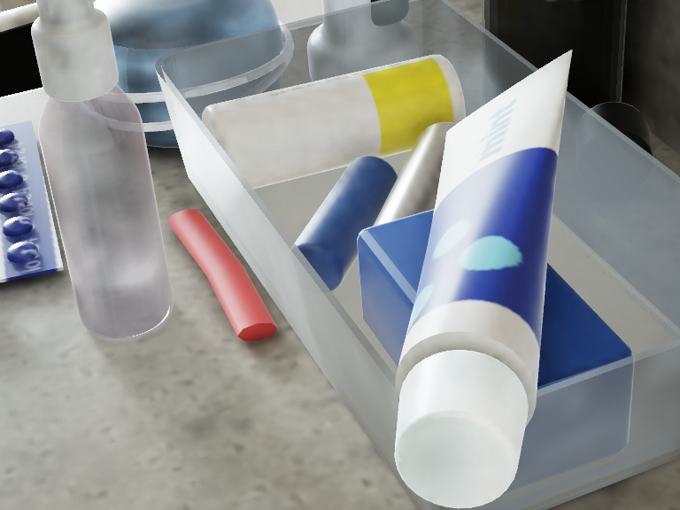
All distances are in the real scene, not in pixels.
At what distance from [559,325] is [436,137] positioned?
114 mm

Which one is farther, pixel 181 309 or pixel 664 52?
pixel 664 52

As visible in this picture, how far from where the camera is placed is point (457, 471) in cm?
24.9

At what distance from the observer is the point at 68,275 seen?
0.413m

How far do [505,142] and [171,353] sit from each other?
112 millimetres

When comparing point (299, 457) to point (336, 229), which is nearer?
point (299, 457)

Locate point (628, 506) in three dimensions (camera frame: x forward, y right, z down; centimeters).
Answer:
(31.8, 6.9, 6.0)

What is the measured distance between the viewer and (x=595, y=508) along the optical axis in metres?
0.318

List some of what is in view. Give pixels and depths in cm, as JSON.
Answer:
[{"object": "small spray bottle", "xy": [74, 131], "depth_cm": 34.5}, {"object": "toothpaste tube", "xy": [482, 185], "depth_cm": 32.6}, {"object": "small red cylinder", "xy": [217, 267], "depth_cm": 40.1}]

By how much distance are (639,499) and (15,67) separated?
1.042m

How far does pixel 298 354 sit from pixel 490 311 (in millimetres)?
115

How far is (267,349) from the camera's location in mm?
376

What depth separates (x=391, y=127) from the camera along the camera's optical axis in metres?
0.436

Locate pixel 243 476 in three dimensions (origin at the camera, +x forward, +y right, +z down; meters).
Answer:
(0.335, -0.024, 0.056)

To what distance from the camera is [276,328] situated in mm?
380

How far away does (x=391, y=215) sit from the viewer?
0.385m

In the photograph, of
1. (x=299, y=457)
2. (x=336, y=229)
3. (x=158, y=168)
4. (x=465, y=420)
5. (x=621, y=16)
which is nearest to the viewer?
(x=465, y=420)

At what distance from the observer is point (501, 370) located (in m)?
0.256
